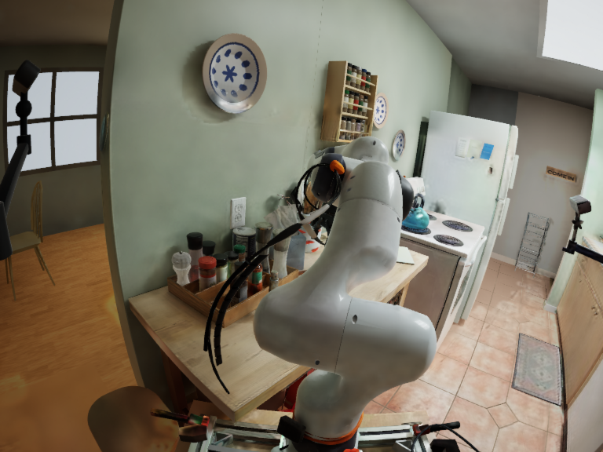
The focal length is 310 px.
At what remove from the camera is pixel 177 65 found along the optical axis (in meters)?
0.767

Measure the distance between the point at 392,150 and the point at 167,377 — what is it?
1.871 meters

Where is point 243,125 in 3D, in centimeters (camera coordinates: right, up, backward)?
(-20.2, 35.0, -103.1)

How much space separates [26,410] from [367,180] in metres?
2.072

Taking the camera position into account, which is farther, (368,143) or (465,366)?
(465,366)

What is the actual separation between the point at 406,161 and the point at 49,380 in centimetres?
294.1

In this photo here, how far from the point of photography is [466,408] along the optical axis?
4.960ft

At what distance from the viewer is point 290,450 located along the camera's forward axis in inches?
17.41

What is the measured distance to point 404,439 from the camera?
1.814 ft

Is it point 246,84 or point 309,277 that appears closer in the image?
point 309,277

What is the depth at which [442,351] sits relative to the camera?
6.746 feet

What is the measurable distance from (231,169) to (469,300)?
7.275 ft

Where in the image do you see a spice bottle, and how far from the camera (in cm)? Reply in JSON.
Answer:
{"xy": [208, 277], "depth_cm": 90.0}

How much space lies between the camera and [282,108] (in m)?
1.144

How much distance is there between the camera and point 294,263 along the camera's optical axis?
1.164m

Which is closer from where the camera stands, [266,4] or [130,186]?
[130,186]

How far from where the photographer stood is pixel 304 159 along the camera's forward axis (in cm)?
133.7

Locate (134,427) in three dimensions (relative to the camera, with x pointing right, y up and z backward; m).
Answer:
(-0.560, -0.676, -0.779)
